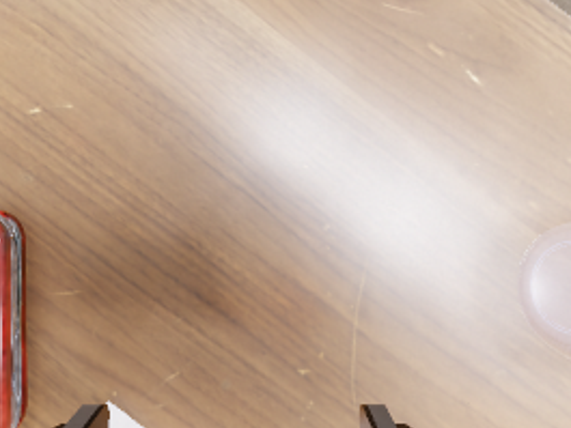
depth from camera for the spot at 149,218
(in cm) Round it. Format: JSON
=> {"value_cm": 27}
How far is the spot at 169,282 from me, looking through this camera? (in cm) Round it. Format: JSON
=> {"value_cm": 27}
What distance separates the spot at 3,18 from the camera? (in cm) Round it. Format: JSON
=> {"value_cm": 26}
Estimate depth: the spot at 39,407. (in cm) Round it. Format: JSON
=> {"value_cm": 27}
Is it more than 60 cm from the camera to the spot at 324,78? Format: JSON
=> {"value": false}
